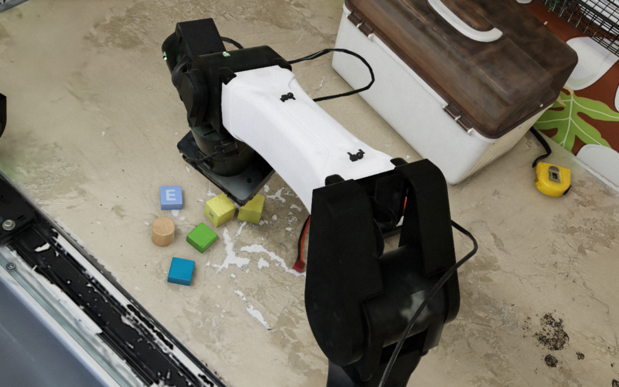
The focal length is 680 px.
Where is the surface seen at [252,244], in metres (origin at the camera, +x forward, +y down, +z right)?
(0.924, 0.069, -0.077)

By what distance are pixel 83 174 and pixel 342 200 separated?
23.70 inches

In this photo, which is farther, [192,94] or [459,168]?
[459,168]

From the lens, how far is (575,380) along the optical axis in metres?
0.913

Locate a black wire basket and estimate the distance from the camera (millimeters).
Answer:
(580, 2), 860 millimeters

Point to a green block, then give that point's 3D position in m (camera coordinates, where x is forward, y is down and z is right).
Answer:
[205, 240], at (0.893, 0.062, -0.136)

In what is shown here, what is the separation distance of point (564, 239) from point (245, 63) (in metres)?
0.675

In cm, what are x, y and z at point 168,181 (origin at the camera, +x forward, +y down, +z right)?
(95.3, -1.7, -19.8)

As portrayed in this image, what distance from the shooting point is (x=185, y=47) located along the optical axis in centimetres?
66.7

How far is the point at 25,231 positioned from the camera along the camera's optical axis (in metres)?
0.860

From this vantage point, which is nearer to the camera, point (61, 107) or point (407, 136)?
point (61, 107)

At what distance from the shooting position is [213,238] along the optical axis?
0.898 metres

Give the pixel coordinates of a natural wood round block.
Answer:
(165, 232)

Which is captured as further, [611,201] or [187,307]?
[611,201]

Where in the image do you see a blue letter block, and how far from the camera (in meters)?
[171, 201], 0.916 meters

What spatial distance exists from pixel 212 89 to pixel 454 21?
1.594 ft

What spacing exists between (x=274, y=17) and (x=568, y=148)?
56.6 cm

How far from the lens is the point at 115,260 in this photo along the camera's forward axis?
865 mm

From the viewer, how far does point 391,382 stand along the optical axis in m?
0.505

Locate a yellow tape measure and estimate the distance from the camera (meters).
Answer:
(555,182), 1.088 meters

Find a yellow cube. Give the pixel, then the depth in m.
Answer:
[214,210], 0.906 m

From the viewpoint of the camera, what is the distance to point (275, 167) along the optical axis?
53.5 cm

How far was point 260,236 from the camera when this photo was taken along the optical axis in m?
0.934
